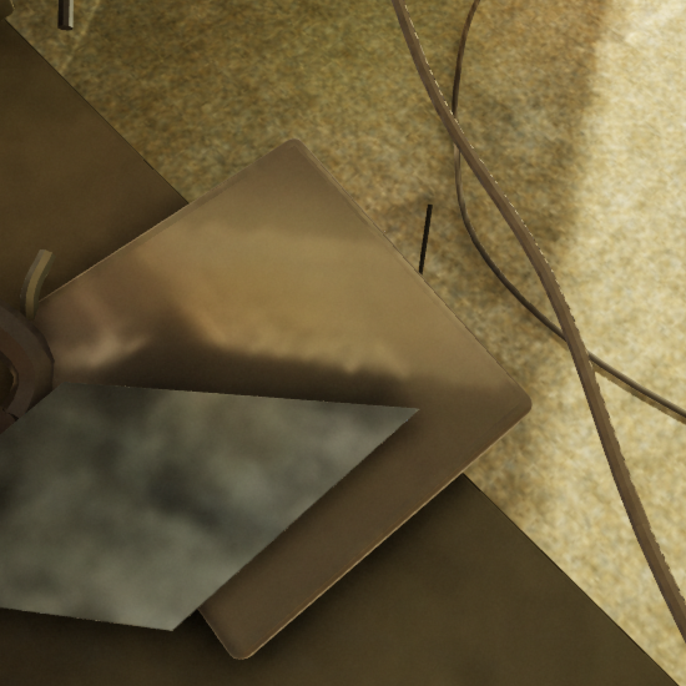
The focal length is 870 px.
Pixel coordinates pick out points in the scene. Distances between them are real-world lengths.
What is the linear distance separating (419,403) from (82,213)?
5.68 inches

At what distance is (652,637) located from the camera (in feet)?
3.483

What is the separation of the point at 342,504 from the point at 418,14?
1239 millimetres

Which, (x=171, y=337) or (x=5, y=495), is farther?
(x=171, y=337)

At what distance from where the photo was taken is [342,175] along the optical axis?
49.25 inches

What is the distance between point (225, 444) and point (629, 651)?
14.3 cm

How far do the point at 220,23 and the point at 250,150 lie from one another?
23.6cm

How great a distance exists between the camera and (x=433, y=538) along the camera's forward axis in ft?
0.952

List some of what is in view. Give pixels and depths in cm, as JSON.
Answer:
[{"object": "flat square plate", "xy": [146, 316], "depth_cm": 28.2}, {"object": "sheet", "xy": [197, 500], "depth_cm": 26.2}]

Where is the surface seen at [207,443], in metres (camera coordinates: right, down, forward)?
(-0.041, 0.030, 0.268)

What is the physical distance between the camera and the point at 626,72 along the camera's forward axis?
134.6 centimetres

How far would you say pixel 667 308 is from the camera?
121.1 cm

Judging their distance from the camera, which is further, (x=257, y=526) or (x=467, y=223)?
(x=467, y=223)

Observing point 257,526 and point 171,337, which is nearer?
point 257,526

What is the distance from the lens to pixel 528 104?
4.311 feet

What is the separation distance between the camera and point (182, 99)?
1.278 m

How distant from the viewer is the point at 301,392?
278 mm

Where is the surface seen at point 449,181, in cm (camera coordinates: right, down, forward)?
(15.5, -23.5, 125.9)
